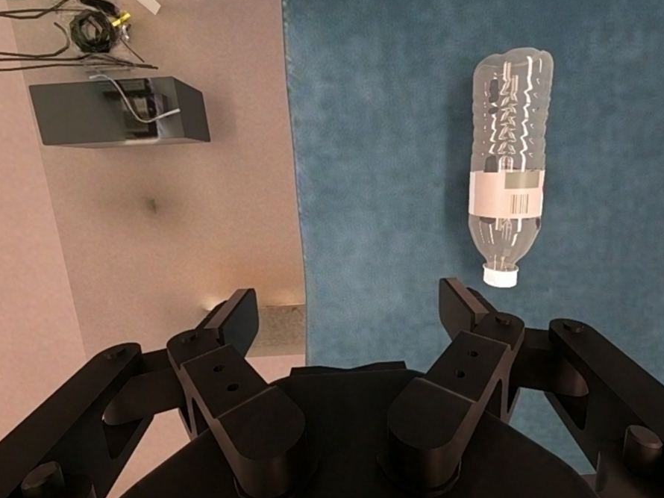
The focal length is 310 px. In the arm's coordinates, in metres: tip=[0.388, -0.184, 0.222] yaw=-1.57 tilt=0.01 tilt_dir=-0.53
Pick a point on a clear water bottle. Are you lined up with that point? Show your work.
Clear water bottle: pixel (512, 160)
Spot straight below the gripper: (346, 225)
Offset right in the image ~ 0.145 m
Offset up in the image ~ 0.062 m
Image right, in the arm's axes = (cos(yaw), sin(yaw)) = (cos(-1.57), sin(-1.57)) = (0.001, -1.000)
Image up, in the arm's axes = (-sin(yaw), cos(yaw)) = (1.000, 0.001)
Move = offset right * image right + offset up * image up = 0.145 * (0.001, -1.000) + 0.062 * (1.000, 0.001) = (0.062, -0.145) m
Target = tip + move = (0.388, -0.184) + (0.062, -0.145) = (0.450, -0.329) m
Length of the move = sqrt(0.062**2 + (-0.145)**2) = 0.158 m
Lined up (within 0.02 m)? 0.158 >= 0.02, so no
